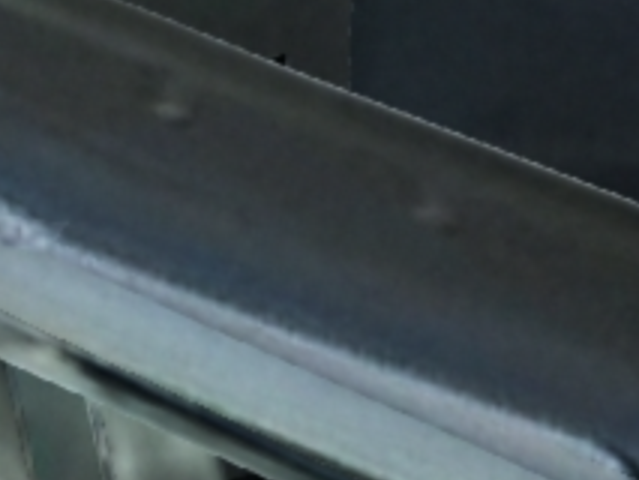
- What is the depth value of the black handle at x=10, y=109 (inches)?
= 21.0
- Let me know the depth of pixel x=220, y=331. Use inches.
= 21.1
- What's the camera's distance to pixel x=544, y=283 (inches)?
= 21.5
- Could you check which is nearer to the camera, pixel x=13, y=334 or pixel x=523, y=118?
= pixel x=13, y=334
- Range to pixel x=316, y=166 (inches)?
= 21.4
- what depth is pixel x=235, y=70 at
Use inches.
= 21.5
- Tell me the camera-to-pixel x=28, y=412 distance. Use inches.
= 22.6
